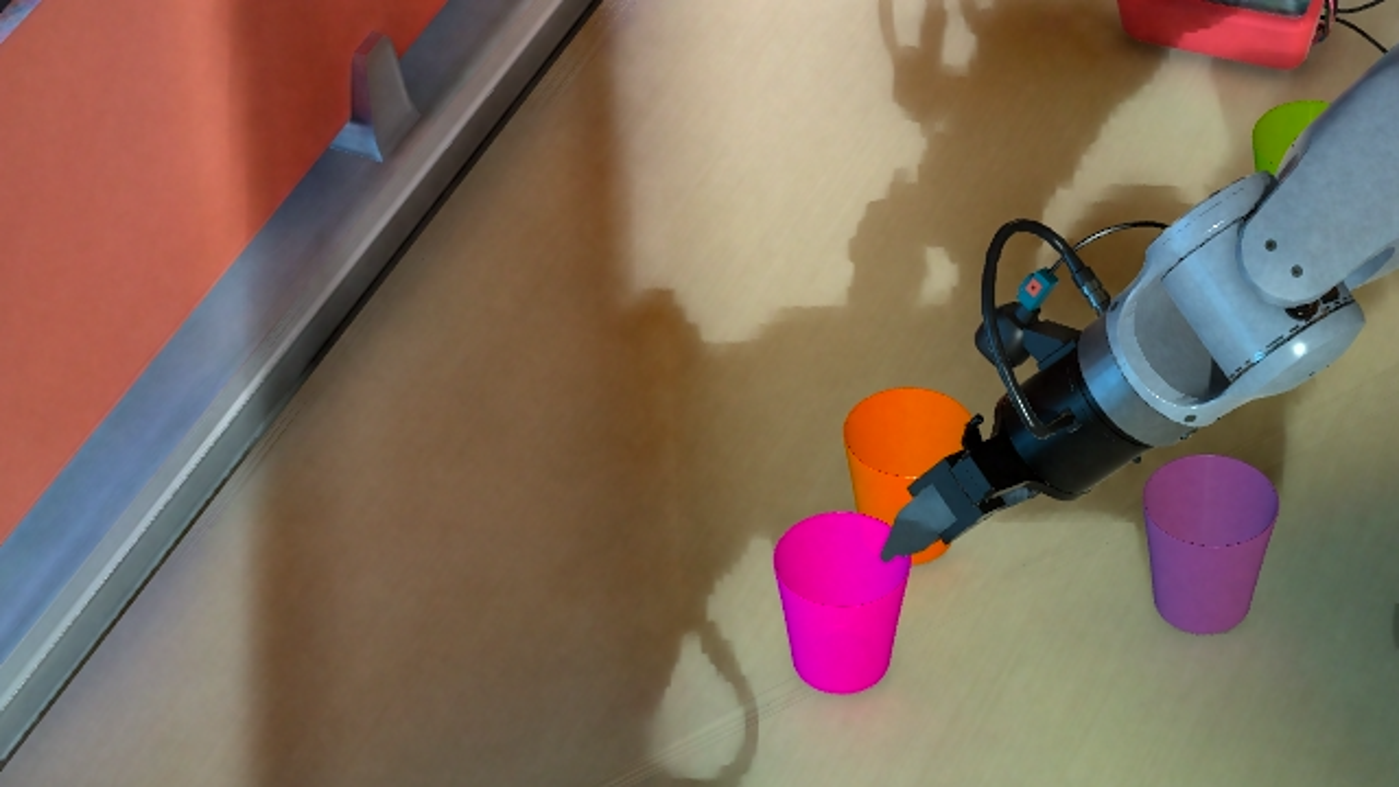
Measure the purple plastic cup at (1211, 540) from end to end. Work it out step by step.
Real size ≈ 10.1 cm
Endpoints: (1211, 454), (1211, 633)
Size in pixels = 633 − 454 = 179 px
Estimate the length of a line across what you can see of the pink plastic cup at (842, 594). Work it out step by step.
Real size ≈ 10.2 cm
Endpoints: (842, 511), (842, 694)
Size in pixels = 694 − 511 = 183 px
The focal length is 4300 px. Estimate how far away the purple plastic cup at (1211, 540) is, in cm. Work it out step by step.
Distance = focal length × real size / size in pixels = 4300 × 10.1 / 179 = 242.6 cm
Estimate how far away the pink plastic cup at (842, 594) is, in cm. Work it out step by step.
Distance = focal length × real size / size in pixels = 4300 × 10.2 / 183 = 239.7 cm
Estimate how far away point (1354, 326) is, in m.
2.149
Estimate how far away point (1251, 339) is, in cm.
214.3
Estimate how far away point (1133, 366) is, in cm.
218.5
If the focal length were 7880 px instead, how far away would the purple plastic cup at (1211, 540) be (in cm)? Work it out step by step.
Distance = focal length × real size / size in pixels = 7880 × 10.1 / 179 = 444.6 cm
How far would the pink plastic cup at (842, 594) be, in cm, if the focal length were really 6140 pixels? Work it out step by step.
Distance = focal length × real size / size in pixels = 6140 × 10.2 / 183 = 342.2 cm
